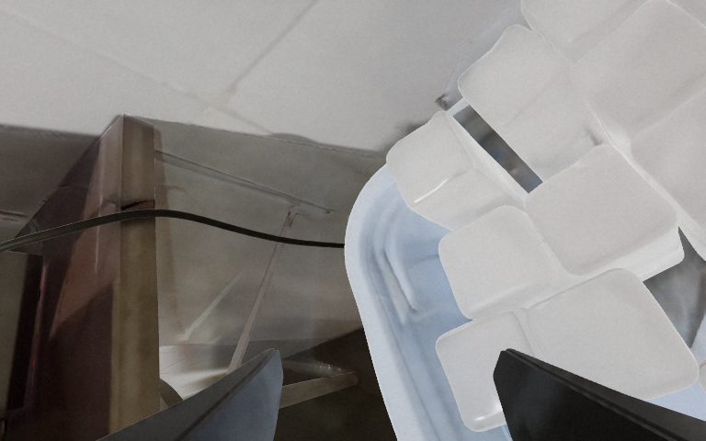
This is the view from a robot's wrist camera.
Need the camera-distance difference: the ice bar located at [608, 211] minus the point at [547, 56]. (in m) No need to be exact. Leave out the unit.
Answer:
-0.03
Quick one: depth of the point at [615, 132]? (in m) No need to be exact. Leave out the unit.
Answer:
0.18
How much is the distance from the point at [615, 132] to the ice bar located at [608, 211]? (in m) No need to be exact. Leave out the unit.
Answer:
0.05
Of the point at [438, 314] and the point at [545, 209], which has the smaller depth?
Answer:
point at [545, 209]
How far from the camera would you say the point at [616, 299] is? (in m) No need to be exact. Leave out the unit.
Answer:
0.14
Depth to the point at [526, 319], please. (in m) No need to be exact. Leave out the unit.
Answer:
0.16
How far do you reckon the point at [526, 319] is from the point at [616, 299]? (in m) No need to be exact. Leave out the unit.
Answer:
0.03
